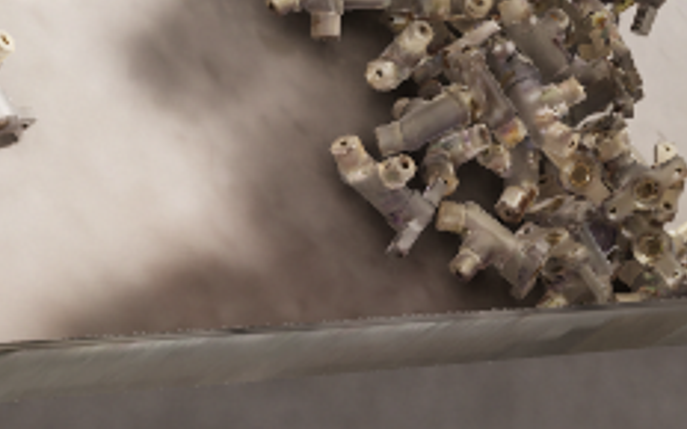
[INFO] camera range to pixel x=57, y=140 (mm): 957
[INFO] pixel x=309, y=252 depth estimate (mm): 1007
[INFO] real distance pixel x=626, y=374 to pixel x=658, y=303 (mm): 1269
[INFO] pixel x=190, y=99 depth estimate (mm): 1008
